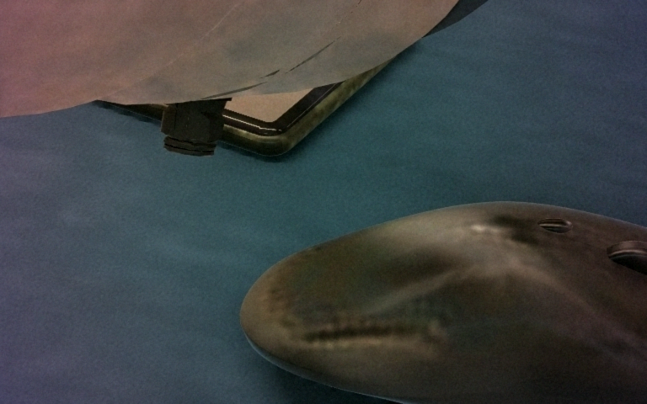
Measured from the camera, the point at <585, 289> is 55.3 cm away.
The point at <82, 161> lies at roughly 66.3 cm from the camera.
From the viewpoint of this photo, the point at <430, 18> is 37.2 cm away.
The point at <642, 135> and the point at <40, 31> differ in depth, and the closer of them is the point at <40, 31>.
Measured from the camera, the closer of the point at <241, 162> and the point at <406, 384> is the point at <406, 384>.
